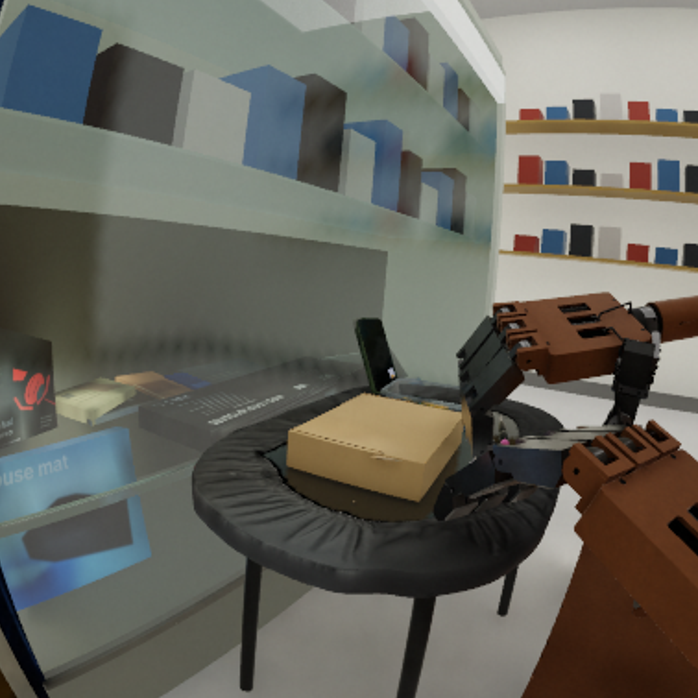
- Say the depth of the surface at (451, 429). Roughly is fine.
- 56 cm
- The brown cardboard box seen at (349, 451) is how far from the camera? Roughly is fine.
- 49 cm
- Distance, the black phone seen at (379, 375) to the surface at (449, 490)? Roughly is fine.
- 50 cm
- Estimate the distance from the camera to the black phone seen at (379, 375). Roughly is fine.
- 86 cm
